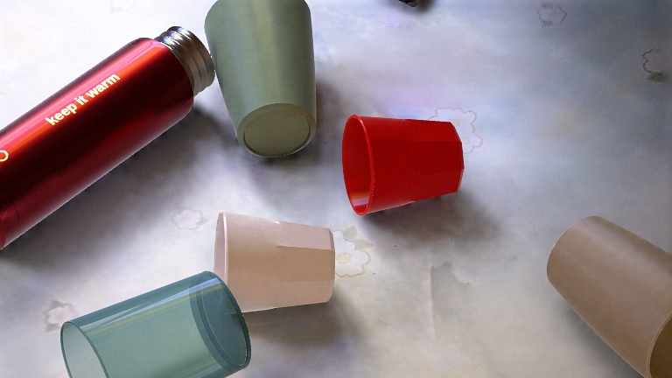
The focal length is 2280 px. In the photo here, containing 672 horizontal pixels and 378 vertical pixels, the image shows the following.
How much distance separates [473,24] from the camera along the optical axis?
160.9 cm

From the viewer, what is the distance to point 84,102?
57.43 inches

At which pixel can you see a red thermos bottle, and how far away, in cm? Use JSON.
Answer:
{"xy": [52, 162], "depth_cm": 143.3}

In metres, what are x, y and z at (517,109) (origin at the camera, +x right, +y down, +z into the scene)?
(0.123, -0.054, 1.544)

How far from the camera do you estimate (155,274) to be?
143.3cm

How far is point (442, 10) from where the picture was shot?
1621 mm

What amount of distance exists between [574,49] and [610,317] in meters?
0.30

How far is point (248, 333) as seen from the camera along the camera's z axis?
139.5 centimetres

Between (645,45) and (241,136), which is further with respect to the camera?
(645,45)

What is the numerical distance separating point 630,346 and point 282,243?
8.55 inches

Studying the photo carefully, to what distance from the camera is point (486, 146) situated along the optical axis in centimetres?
151.7

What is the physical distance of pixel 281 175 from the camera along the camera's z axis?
4.914 feet

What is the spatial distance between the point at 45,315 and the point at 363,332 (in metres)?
0.20

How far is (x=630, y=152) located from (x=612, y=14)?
0.14 meters

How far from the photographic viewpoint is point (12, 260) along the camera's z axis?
1.44 metres

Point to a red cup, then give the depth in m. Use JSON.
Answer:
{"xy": [394, 154], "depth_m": 1.433}

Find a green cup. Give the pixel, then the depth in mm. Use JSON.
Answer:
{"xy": [265, 35], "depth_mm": 1500}

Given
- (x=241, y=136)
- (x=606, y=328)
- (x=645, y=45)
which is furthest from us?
(x=645, y=45)

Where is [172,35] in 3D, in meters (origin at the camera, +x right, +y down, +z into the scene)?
(-0.109, -0.102, 1.521)

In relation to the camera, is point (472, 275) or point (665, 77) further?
point (665, 77)
